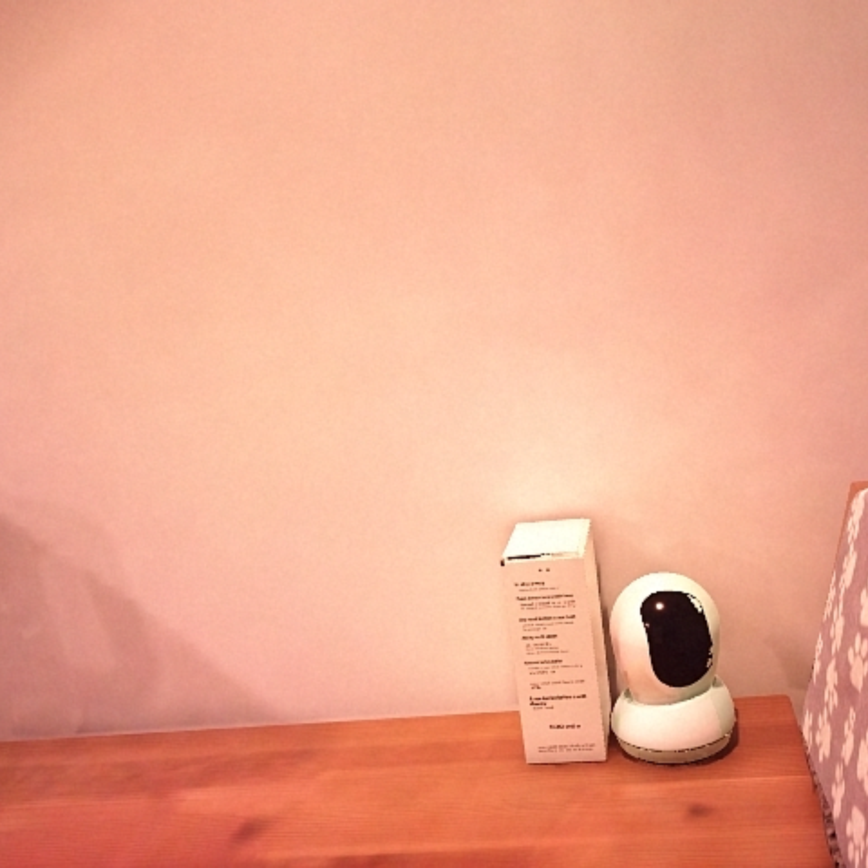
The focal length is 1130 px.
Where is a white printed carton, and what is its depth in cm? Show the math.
Location: (563, 550)
Endpoints: (543, 521), (569, 762)
Size in the image = sqrt((569 - 543)**2 + (762 - 521)**2) = 242 px
Actual size ~ 16.3 cm
Distance from the camera = focal length * actual size / size in the image = 1130 * 16.3 / 242 = 76.1 cm
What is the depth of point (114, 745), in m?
0.873
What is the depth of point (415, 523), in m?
0.827
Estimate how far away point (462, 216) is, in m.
0.777
